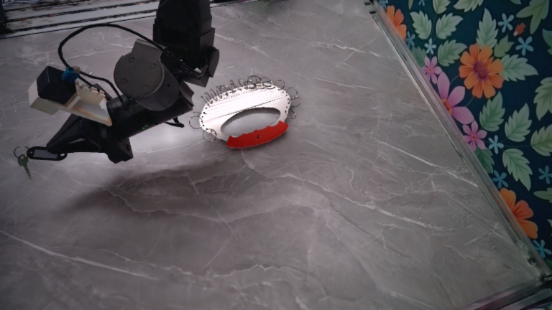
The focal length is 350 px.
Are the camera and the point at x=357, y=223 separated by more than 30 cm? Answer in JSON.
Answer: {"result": true}
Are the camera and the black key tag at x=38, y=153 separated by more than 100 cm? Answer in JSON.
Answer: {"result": false}
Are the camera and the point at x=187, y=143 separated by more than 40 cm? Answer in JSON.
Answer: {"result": true}
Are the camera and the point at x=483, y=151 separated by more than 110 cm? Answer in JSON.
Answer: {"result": false}
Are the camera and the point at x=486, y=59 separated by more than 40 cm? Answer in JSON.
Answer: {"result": true}
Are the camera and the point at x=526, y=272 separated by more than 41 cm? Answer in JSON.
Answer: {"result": true}
